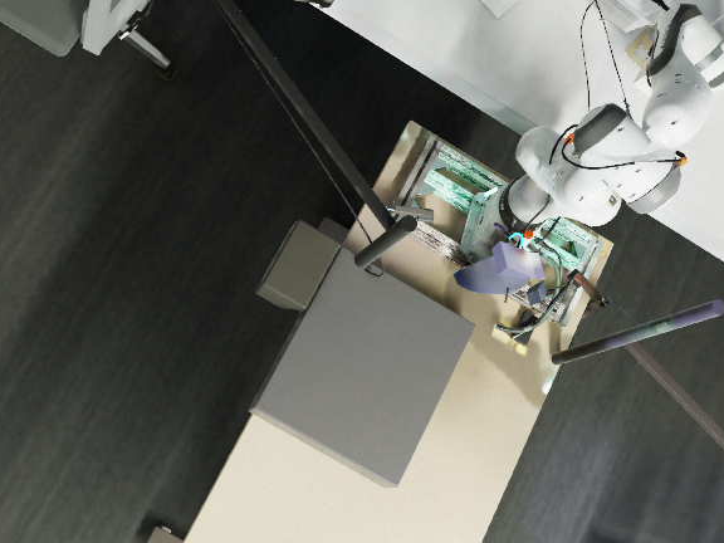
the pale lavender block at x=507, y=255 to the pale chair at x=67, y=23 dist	1.2 metres
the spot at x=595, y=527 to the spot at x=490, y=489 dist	1.2 metres
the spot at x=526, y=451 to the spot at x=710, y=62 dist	1.7 metres
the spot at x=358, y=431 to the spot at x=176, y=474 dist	1.1 metres
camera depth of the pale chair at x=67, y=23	2.8 metres
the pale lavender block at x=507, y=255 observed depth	2.4 metres
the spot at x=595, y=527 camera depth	3.6 metres
